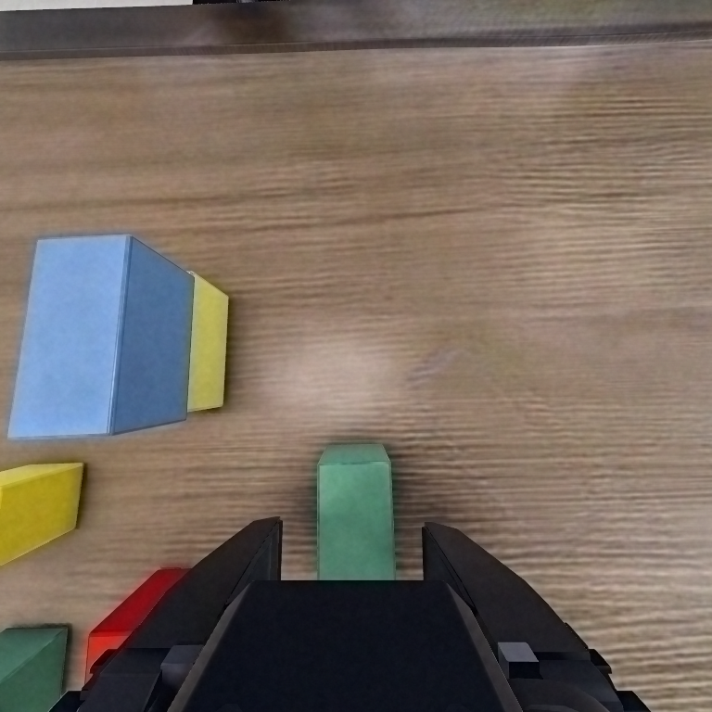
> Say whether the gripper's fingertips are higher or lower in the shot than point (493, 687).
higher
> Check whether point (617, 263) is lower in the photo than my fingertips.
no
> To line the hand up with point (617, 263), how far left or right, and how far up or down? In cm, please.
14.8 cm to the right, 12.7 cm up
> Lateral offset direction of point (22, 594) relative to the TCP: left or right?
left
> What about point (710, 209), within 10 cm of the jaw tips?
no
